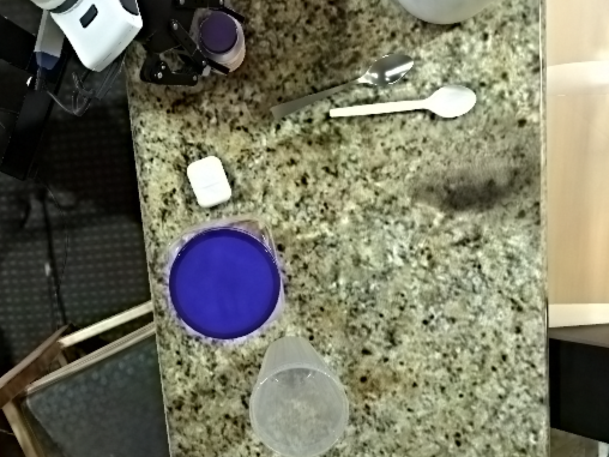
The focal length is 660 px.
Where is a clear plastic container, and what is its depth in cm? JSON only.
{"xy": [306, 409], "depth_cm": 79.2}
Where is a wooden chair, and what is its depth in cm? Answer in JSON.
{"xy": [100, 403], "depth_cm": 123.3}
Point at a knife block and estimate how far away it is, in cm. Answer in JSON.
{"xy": [596, 373], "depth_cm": 83.0}
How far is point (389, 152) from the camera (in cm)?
80.6
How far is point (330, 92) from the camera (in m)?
0.785
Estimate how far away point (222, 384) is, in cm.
87.0
